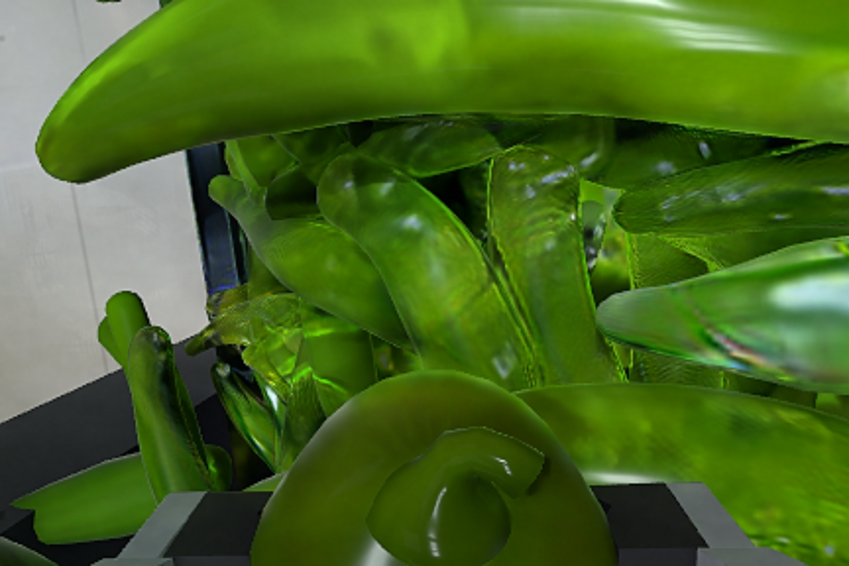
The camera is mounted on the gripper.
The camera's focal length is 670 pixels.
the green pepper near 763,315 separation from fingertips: 9.3 centimeters
